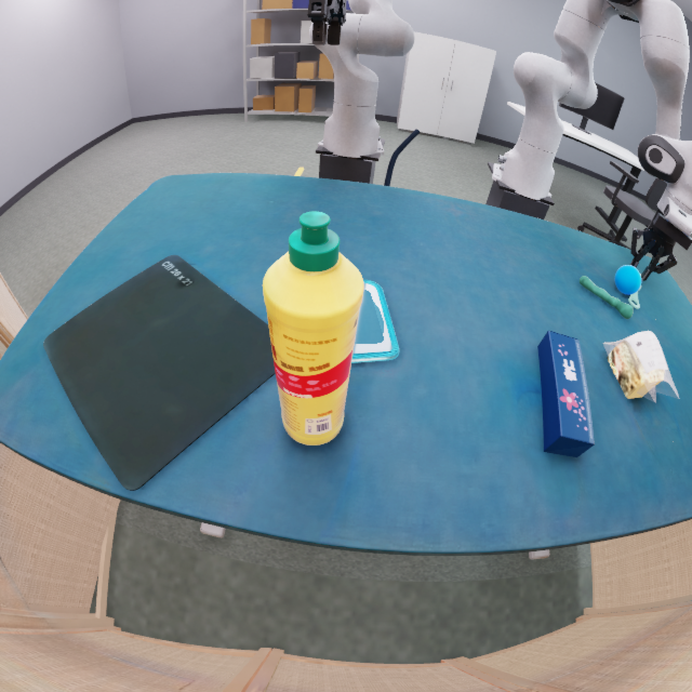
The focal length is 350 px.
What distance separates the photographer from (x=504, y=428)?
0.36 m

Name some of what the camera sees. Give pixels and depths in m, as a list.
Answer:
- blue ball [626,280]: 0.539 m
- packaged food [651,371]: 0.360 m
- dark blue box [571,423]: 0.326 m
- yellow bottle [318,337]: 0.203 m

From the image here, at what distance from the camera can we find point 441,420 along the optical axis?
363mm

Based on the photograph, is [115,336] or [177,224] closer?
[115,336]

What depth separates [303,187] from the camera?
2.255 feet

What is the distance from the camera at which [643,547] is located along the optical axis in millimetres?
602

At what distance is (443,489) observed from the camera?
31.3cm

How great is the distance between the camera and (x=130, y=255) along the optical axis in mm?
509

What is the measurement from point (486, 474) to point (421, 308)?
0.24 m

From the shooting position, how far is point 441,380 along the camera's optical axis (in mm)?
398

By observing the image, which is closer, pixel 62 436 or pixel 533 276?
pixel 62 436

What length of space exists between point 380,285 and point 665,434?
1.630 feet

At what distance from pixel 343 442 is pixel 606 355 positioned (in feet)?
1.43

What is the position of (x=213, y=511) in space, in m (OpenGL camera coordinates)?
(-0.121, -0.151, -0.281)

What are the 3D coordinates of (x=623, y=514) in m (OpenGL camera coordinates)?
(0.326, -0.198, -0.289)

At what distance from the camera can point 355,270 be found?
0.676ft

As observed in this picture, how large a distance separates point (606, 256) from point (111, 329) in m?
0.99

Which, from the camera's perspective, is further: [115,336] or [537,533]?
[115,336]
